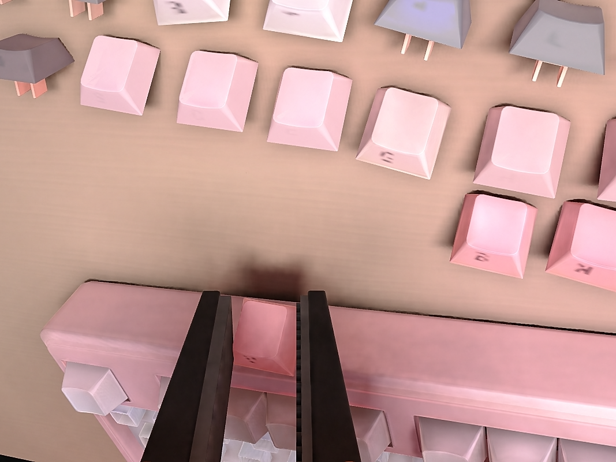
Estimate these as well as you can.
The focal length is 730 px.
- Give me the depth of the point at column 380, row 130.
- I'd say 17.0cm.
- Work out how far the point at column 552, row 341 is from the camera's viewpoint.
- Somewhere near 20.3cm.
- Give me the range from the camera to the keycap located at column 17, row 53.
- Approximately 18.8cm.
- What's the depth of the point at column 111, row 452 in this frame?
- 35.3cm from the camera.
- I'd like the distance from the camera to the point at column 536, row 30.
- The camera is 14.2cm from the point at column 536, row 30.
- What distance separates the point at column 368, row 160 from the camera?
- That's 17.5cm.
- Tell me the distance from the viewpoint to the point at column 381, row 45.
- Its depth is about 17.1cm.
